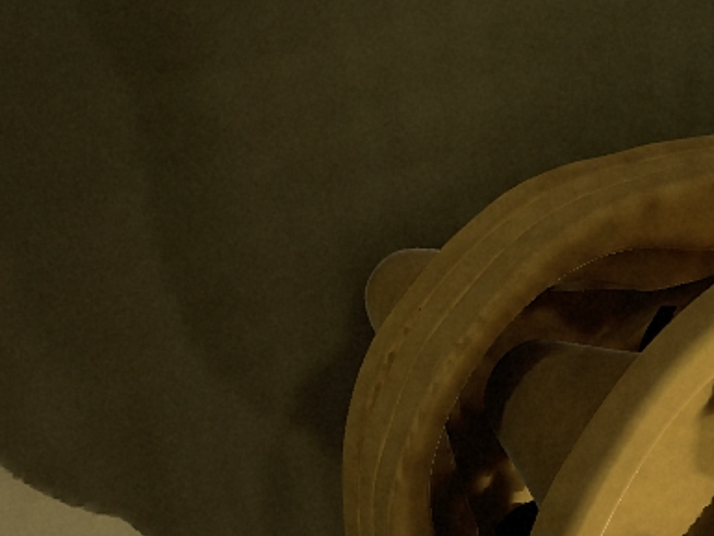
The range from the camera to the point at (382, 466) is 11.8 cm.
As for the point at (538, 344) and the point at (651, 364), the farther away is the point at (538, 344).
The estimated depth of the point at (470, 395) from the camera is 17.6 cm.
